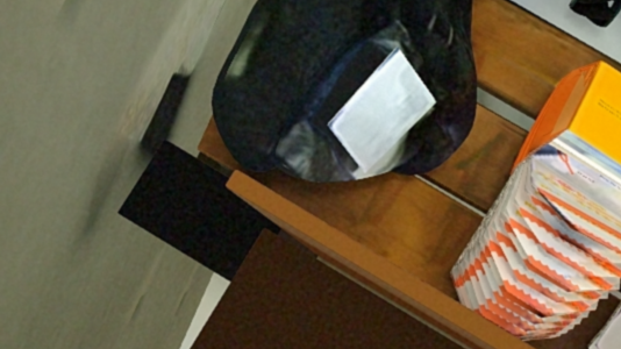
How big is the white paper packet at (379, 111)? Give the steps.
Actual span ≈ 9.4 cm
Endpoints: (344, 147), (417, 73)
Span in pixels = √((417 − 344)² + (147 − 73)²) = 104 px
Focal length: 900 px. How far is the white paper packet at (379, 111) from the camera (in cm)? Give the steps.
Distance = focal length × actual span ÷ span in pixels = 900 × 9.4 ÷ 104 = 81.3 cm
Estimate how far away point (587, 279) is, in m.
0.712
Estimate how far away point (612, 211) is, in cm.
78.7
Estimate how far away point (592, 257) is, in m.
0.706
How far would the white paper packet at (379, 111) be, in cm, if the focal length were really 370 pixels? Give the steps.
Distance = focal length × actual span ÷ span in pixels = 370 × 9.4 ÷ 104 = 33.4 cm
